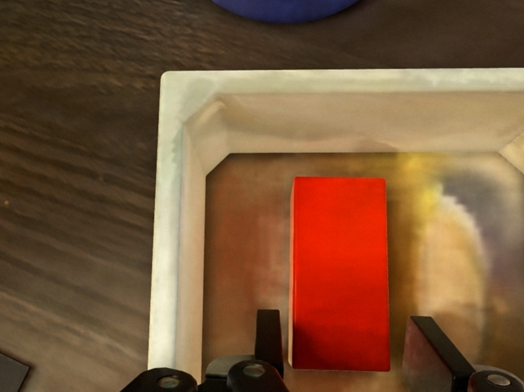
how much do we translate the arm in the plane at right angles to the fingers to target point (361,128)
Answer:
Right: 0.3 inches; up: 2.5 inches
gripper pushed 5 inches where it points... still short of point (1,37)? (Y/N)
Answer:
N
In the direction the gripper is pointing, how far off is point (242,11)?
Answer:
2.9 inches
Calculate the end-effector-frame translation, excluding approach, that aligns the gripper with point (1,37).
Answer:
Left: 5.2 inches; up: 3.9 inches
